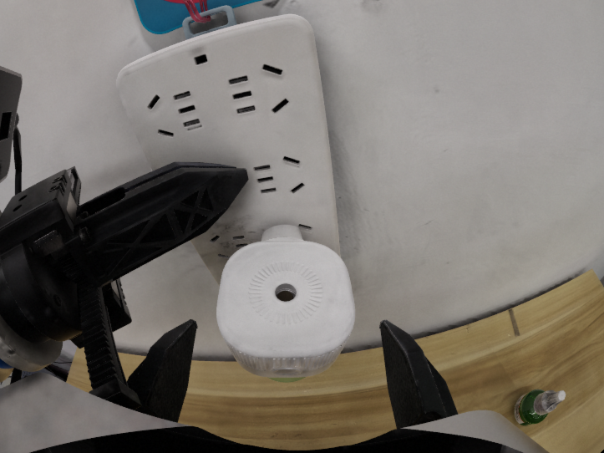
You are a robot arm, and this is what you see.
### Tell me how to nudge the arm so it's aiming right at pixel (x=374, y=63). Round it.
That's 4 centimeters right and 12 centimeters up.

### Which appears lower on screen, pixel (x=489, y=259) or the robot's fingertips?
In the photo, the robot's fingertips appear lower than pixel (x=489, y=259).

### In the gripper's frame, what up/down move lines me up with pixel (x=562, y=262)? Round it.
The gripper should go 8 centimeters down.

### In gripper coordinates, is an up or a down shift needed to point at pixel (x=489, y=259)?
Move down.

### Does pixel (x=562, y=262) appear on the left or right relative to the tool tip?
Right, judging by the image.

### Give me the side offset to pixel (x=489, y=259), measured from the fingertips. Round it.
About 20 centimeters right.

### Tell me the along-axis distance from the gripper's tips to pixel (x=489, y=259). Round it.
About 10 centimeters.

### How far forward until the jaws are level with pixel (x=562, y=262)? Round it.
Around 12 centimeters forward.

